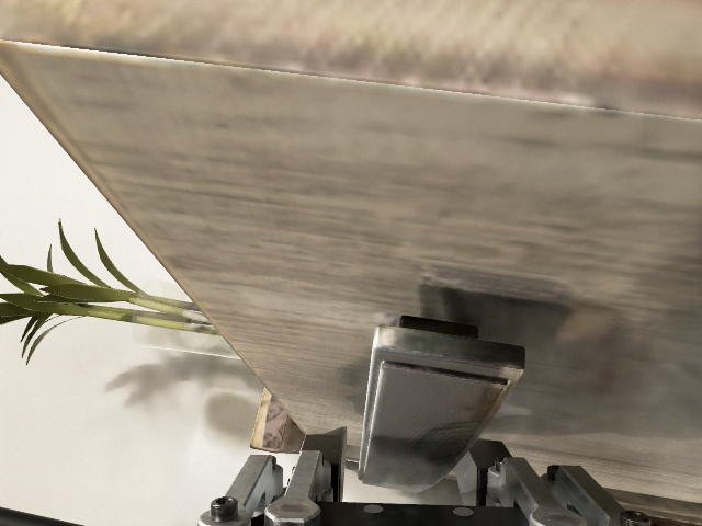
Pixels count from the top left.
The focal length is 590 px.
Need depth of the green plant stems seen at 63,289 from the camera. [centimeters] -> 63.4 cm
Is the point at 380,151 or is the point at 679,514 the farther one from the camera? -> the point at 679,514
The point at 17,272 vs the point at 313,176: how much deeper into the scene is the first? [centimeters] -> 58.2 cm
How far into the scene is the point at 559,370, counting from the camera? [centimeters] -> 12.6 cm
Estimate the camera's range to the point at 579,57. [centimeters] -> 5.1 cm
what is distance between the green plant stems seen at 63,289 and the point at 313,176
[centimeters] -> 64.5 cm
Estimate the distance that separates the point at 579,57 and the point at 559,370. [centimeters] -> 8.8 cm
